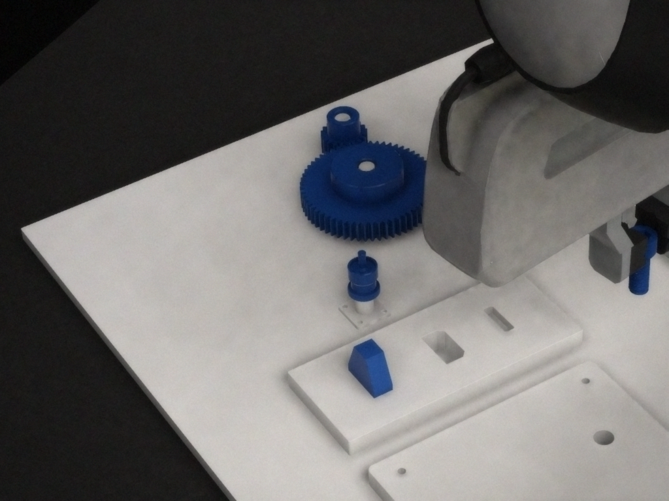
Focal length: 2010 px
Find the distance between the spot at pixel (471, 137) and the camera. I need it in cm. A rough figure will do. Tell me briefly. The camera is 69 cm from the spot at pixel (471, 137).
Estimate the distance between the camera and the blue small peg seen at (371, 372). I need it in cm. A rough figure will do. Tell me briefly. Estimated at 82 cm.
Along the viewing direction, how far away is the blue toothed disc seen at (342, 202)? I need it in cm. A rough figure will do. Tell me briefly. Roughly 92 cm.
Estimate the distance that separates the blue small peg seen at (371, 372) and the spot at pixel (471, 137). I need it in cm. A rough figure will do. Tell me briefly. roughly 16 cm
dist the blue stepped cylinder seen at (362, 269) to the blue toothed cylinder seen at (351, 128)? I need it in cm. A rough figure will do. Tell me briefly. It comes to 11 cm.
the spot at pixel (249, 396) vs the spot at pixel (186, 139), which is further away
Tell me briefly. It would be the spot at pixel (186, 139).
